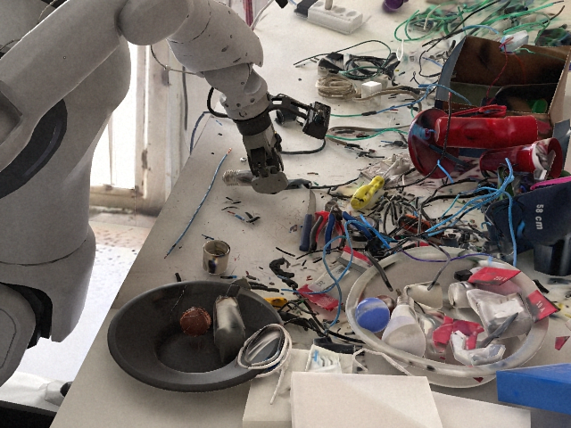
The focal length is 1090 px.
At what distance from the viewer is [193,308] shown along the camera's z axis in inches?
61.31

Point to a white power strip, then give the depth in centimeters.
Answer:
[350,18], 255.1 centimeters

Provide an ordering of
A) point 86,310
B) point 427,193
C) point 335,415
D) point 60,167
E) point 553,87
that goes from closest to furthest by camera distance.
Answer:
point 335,415, point 60,167, point 427,193, point 553,87, point 86,310

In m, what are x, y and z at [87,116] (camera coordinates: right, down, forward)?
(-0.289, -0.143, 1.586)

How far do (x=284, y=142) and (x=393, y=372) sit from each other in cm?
68.3

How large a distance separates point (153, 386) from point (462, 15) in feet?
5.193

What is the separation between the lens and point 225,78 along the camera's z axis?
168.7 centimetres

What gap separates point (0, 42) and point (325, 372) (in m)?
0.630

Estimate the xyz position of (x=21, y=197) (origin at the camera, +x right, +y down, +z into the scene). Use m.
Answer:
(-0.406, -0.025, 1.671)

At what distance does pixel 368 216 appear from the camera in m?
1.851

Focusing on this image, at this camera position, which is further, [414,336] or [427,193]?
[427,193]

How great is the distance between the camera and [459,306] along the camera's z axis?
1.613 metres

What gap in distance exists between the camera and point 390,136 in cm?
210.3

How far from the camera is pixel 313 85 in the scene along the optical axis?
2290 millimetres

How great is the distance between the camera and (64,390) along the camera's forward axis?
2292 mm

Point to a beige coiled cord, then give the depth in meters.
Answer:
[334,81], 2.264 meters

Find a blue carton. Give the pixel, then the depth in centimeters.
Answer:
(539, 393), 137.4 centimeters

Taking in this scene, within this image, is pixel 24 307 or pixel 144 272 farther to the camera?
pixel 24 307

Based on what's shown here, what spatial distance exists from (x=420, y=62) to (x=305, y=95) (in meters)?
0.323

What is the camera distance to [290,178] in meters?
1.948
